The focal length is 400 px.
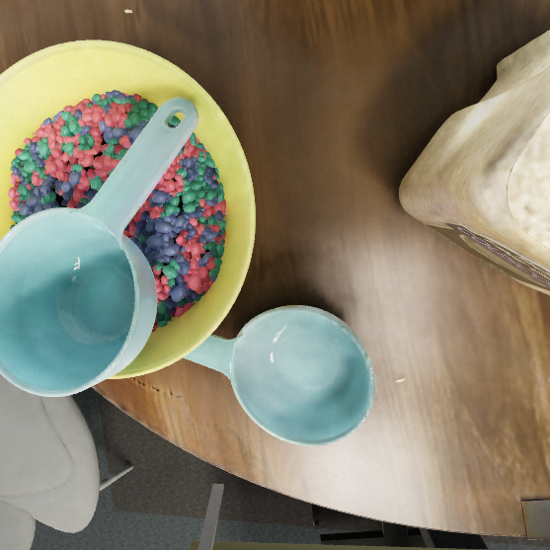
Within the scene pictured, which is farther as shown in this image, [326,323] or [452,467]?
[452,467]

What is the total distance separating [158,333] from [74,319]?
0.053 meters

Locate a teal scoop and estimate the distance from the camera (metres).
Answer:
[87, 304], 0.226 metres

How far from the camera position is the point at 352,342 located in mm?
248

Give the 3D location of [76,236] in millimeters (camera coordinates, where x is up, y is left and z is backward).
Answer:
(23, 115, -208)

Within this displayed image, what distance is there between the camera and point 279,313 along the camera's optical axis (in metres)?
0.253

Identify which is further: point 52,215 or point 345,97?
point 345,97

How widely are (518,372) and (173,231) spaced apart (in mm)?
223

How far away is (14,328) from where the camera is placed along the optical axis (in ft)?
0.637

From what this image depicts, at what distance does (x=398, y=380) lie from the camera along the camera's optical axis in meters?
0.273

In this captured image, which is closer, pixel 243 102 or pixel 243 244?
pixel 243 244

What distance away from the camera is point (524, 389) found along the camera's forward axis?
0.901ft

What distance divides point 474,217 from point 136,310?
0.135 meters

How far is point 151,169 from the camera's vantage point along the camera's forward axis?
17.8 centimetres

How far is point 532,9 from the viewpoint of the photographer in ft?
0.779

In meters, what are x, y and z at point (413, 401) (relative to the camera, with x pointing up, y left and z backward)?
(-0.079, -0.082, -0.277)

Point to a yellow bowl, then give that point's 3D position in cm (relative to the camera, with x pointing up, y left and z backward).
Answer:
[0, 133], at (8.2, 15.9, -20.0)

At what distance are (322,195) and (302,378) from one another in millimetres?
118

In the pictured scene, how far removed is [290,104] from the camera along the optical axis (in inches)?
9.66
